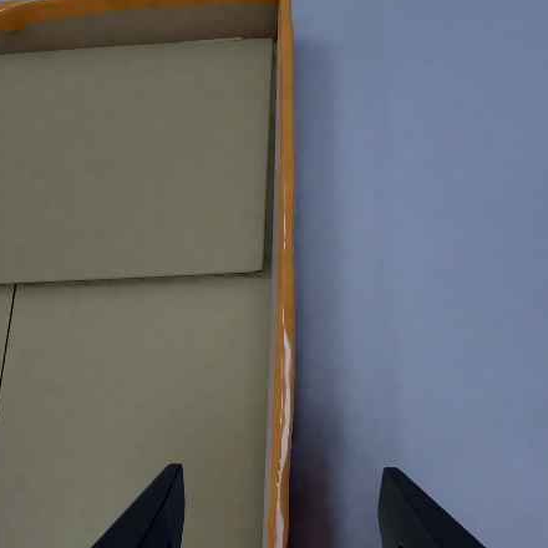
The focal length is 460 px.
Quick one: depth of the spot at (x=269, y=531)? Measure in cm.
~14.3 cm

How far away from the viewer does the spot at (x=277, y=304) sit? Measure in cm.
~16.8 cm

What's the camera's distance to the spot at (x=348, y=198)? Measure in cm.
~20.0 cm

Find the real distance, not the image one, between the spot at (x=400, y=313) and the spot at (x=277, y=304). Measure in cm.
~5.3 cm

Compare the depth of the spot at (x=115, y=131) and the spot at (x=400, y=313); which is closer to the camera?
The spot at (x=400, y=313)

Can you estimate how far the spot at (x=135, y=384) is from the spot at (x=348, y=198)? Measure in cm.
~12.1 cm

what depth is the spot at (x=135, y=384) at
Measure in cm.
~19.2 cm

